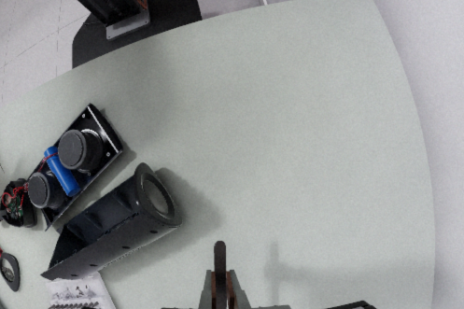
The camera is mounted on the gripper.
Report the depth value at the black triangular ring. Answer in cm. 28.9 cm
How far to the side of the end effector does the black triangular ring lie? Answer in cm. left by 32.6 cm
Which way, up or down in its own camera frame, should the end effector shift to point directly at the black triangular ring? down
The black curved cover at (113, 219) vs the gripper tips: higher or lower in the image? higher
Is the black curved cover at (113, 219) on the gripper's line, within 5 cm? no
